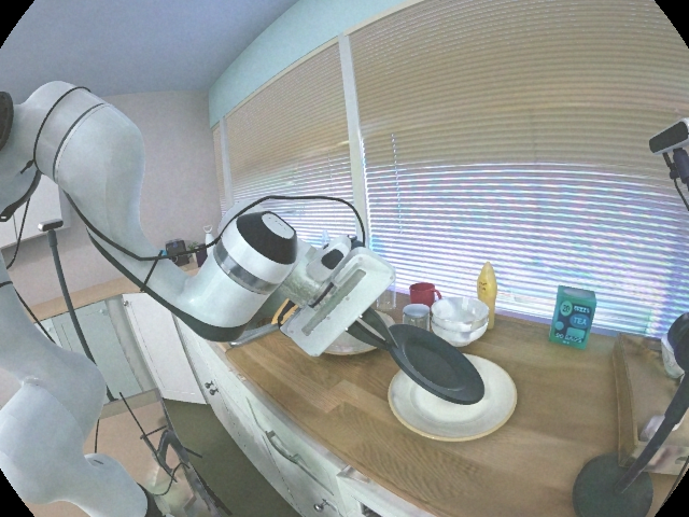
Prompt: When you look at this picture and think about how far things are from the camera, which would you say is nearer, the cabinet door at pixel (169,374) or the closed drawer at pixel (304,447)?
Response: It's the closed drawer.

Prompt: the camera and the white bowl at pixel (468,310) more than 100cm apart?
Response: No.

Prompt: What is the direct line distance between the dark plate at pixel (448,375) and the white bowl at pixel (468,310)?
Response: Somewhere around 30.1cm.

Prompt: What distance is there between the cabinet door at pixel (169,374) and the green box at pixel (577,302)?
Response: Straight line: 224.5cm.

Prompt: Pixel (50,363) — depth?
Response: Roughly 17.6cm from the viewpoint.

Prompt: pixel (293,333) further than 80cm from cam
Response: No.

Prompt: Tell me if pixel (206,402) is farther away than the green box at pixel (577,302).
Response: Yes.

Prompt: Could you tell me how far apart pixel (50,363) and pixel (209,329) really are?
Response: 22.6cm or so.

